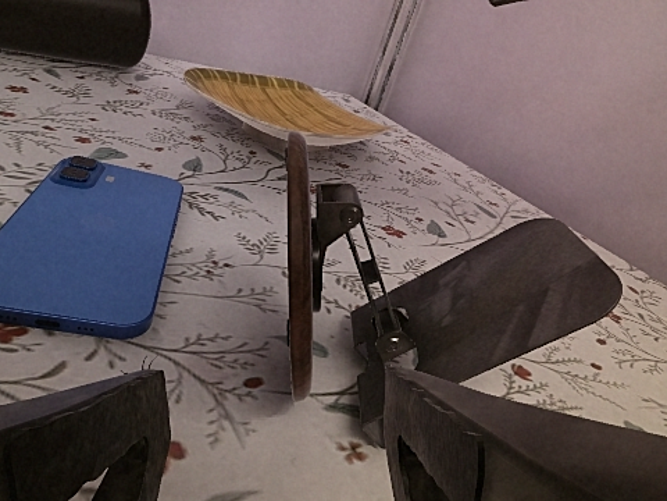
nearer the camera, the spot at (567, 93) or the spot at (292, 466) = The spot at (292, 466)
range delta the spot at (89, 112) minus the phone stand @ (552, 287) = 20.5 centimetres
the spot at (110, 388) depth from viewpoint = 6.6 centimetres
the spot at (284, 82) or the spot at (29, 56) farther away = The spot at (284, 82)
the spot at (473, 184) z-depth = 56.2 centimetres
